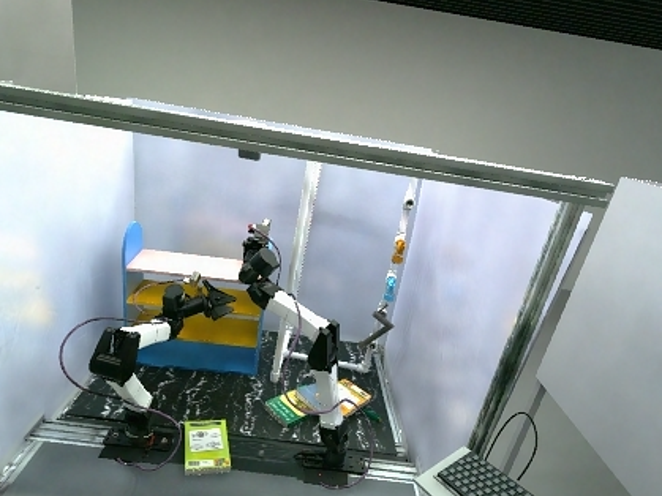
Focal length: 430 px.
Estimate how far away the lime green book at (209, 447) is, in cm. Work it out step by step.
Physical size ≈ 13.1 cm
Edge pixels: (184, 447), (228, 447)
Size in pixels = 228 - 184 = 44 px
Depth = focal length · physical size / size in pixels = 430 · 13.1 / 44 = 128.0 cm
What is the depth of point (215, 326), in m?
1.76
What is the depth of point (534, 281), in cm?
84.5
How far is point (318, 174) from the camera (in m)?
1.74
